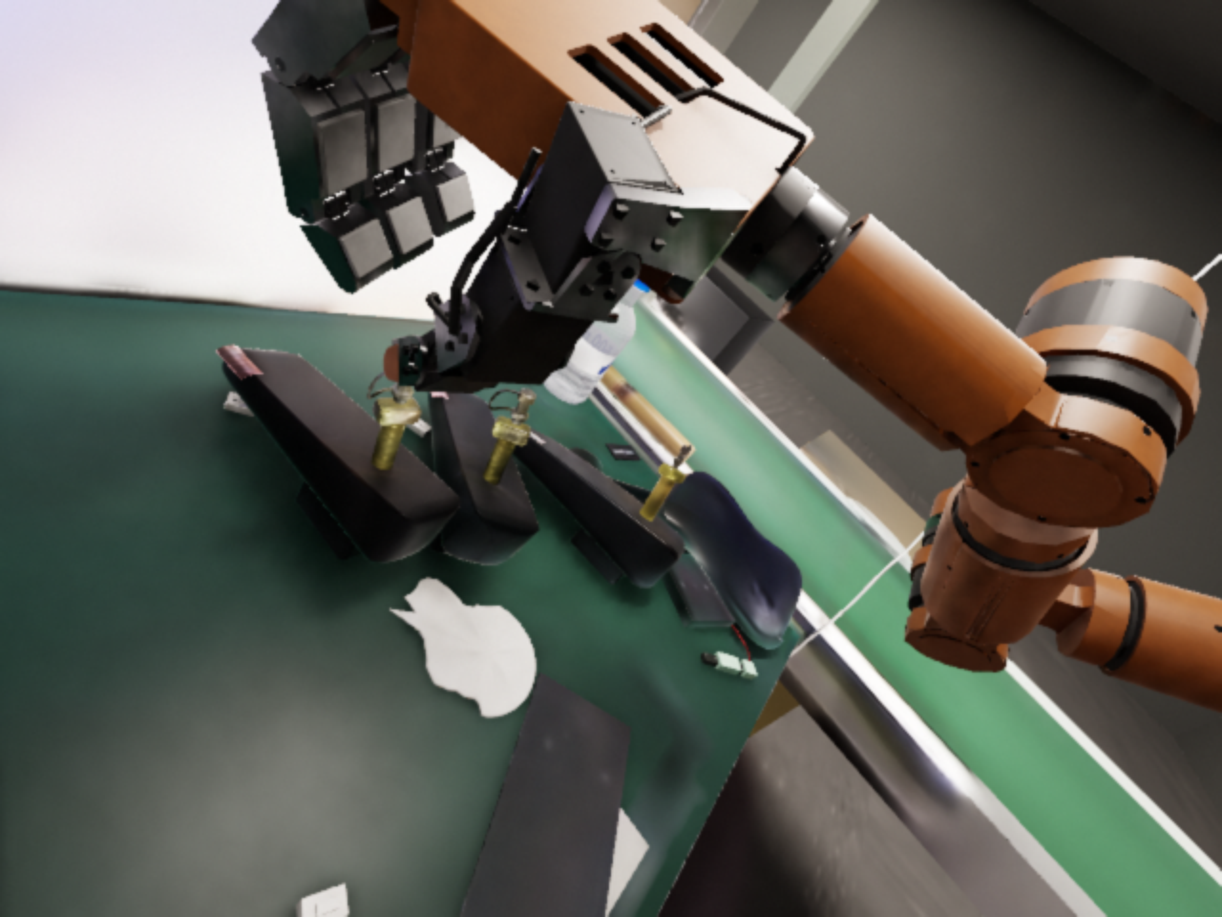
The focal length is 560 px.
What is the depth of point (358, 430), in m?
0.39
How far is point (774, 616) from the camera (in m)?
0.62
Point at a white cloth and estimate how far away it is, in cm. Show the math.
Pixel: (505, 660)
Opposite edges: (410, 607), (531, 687)
Apparent span = sqrt((531 - 410)^2 + (687 - 607)^2) = 145 px
Real span ≈ 9.8 cm
Depth = focal length * real span / apparent span = 560 * 9.8 / 145 = 37.8 cm
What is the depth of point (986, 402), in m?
0.21
